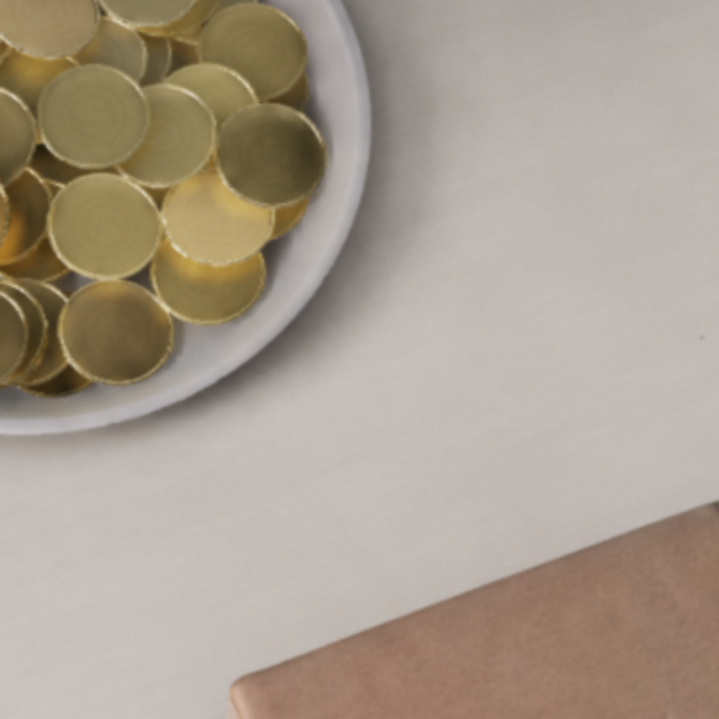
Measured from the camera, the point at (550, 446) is 763 mm away.
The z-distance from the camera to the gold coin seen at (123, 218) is 773 mm.
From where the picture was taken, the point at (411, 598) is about 744 mm away.
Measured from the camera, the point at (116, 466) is 755 mm away.
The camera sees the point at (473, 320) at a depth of 777 mm.
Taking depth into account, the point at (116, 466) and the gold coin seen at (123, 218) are 75 mm apart.
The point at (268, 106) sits 787 mm from the camera.
